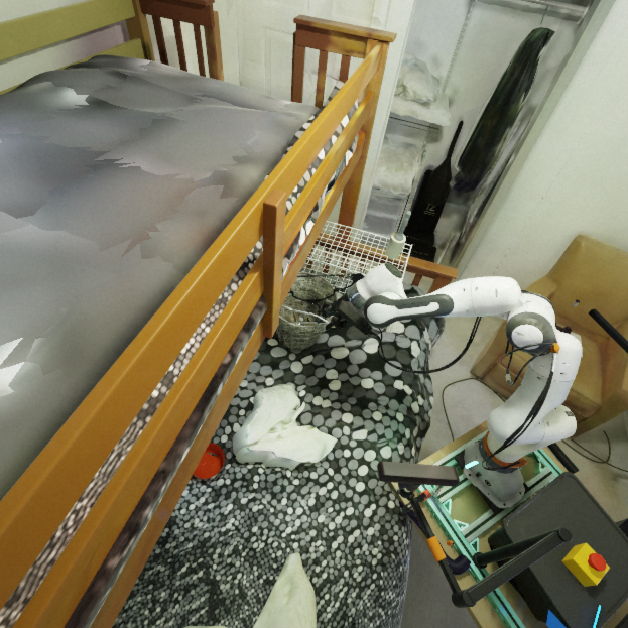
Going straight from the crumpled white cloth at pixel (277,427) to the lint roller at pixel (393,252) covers 84 cm.
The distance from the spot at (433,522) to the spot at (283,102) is 148 cm.
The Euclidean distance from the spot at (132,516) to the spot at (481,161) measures 284 cm.
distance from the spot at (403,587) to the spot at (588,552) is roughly 57 cm
